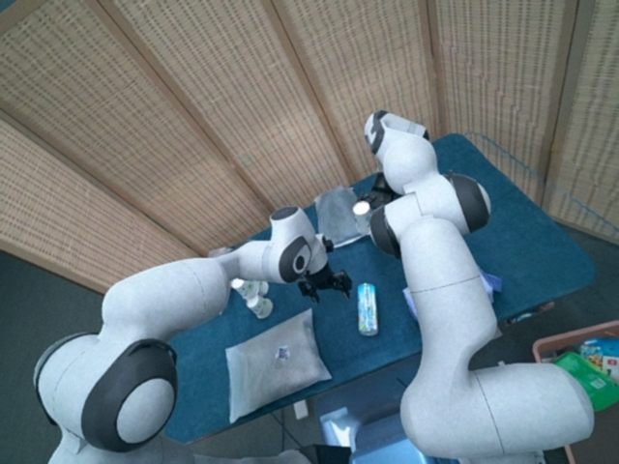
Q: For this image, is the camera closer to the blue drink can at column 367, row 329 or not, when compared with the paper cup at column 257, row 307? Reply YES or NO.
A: YES
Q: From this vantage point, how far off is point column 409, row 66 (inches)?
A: 53.0 inches
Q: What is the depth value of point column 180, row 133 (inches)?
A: 52.2 inches
